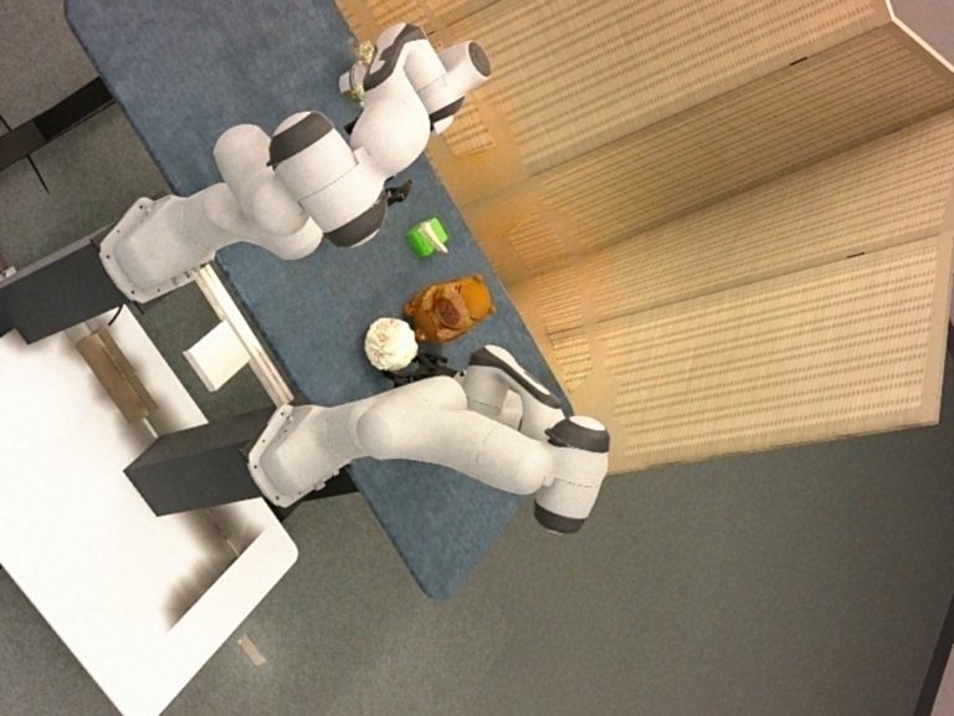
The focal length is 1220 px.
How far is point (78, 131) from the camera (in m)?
3.163
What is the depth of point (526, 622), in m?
4.020
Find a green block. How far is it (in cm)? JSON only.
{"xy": [421, 250], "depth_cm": 288.9}
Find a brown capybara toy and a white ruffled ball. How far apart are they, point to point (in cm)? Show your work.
Brown capybara toy: at (451, 305), depth ≈ 274.6 cm
White ruffled ball: at (394, 342), depth ≈ 267.2 cm
Gap in the image plane ≈ 14.9 cm
Depth gap = 274.6 - 267.2 = 7.4 cm
Total distance = sqrt(gap in the image plane^2 + depth gap^2) = sqrt(14.9^2 + 7.4^2) = 16.6 cm
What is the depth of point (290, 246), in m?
2.165
